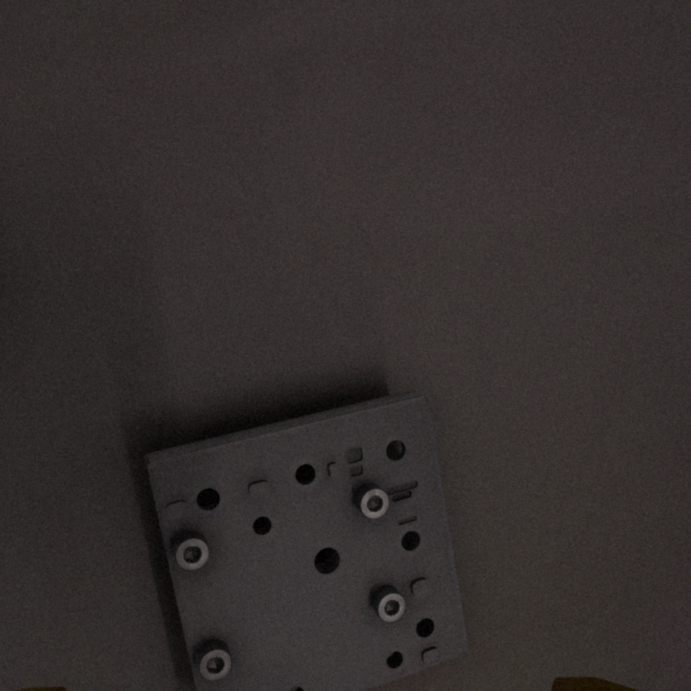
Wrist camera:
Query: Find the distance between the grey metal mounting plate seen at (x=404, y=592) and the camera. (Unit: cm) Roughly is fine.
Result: 29 cm
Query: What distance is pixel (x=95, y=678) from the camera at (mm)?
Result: 298 mm
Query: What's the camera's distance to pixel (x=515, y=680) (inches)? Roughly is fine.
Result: 14 in
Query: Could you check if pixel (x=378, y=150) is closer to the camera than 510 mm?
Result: yes
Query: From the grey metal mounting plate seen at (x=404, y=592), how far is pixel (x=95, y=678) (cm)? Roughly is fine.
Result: 14 cm
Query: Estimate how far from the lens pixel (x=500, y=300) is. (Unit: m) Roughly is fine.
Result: 0.34 m
